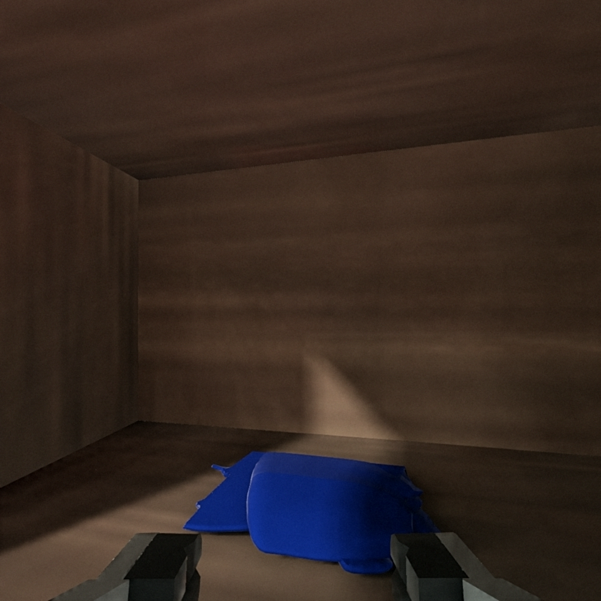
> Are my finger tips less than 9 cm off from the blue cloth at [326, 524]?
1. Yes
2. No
2
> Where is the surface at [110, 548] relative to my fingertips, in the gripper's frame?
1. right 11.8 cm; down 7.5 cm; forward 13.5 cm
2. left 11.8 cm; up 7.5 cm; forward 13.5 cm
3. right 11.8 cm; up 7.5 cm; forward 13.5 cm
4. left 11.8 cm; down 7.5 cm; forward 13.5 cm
4
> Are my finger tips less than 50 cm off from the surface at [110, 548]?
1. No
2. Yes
2
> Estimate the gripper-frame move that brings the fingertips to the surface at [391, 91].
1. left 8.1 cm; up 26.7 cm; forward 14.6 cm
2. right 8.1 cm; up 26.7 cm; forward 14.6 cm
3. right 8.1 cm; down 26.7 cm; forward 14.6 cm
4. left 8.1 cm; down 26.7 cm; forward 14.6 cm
2
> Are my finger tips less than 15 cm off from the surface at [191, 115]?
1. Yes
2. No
2
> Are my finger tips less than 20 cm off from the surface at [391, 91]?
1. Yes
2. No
2
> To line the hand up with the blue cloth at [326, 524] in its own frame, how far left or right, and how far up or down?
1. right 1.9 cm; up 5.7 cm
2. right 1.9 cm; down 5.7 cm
2
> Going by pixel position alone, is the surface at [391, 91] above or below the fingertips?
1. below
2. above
2
